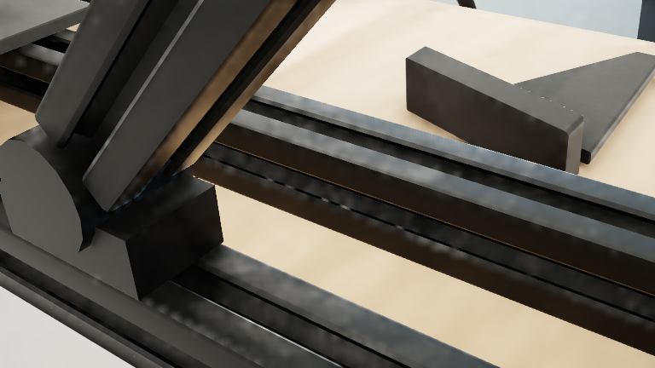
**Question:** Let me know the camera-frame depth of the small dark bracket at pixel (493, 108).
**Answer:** Its depth is about 204 millimetres.

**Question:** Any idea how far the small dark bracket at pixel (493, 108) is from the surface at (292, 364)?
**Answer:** They're about 102 millimetres apart.

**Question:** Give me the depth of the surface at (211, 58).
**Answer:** The camera is 100 millimetres from the surface at (211, 58).

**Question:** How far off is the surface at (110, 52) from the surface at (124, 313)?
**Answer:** My estimate is 52 millimetres.

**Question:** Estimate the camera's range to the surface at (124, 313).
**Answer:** Its depth is about 145 millimetres.

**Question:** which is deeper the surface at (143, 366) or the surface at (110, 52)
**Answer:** The surface at (143, 366) lies farther out.

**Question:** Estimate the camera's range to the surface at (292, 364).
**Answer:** I'd estimate 124 millimetres.

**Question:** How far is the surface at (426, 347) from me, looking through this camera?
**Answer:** 126 millimetres, roughly.

